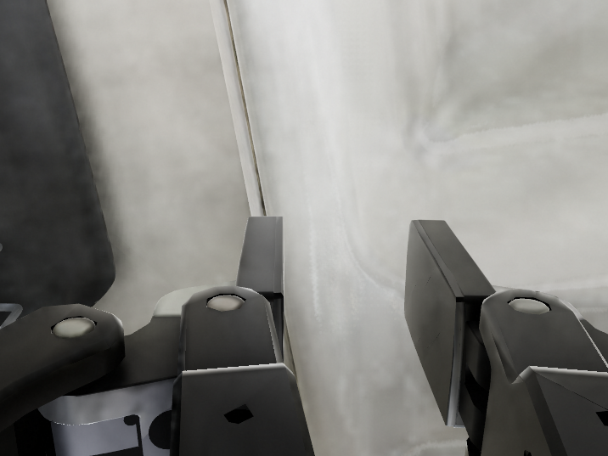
- What depth would a depth sensor at the camera report for point [441, 116]?
[a] 66 cm
[b] 46 cm
[c] 93 cm
[d] 131 cm
- [b]
- Can you measure point [38, 41] to point [441, 116]?
[a] 28 cm
[b] 19 cm
- [a]
- Can you estimate how far point [401, 90] is from point [284, 183]?
[a] 7 cm
[b] 27 cm
[c] 18 cm
[d] 11 cm
- [c]
- How far does the camera sit from point [401, 90]?
[a] 71 cm
[b] 27 cm
[c] 44 cm
- [c]
- distance camera point [38, 41]
[a] 28 cm
[b] 51 cm
- [a]
- Along the viewing direction, how far away is point [436, 36]?
[a] 45 cm
[b] 165 cm
[c] 86 cm
- [a]
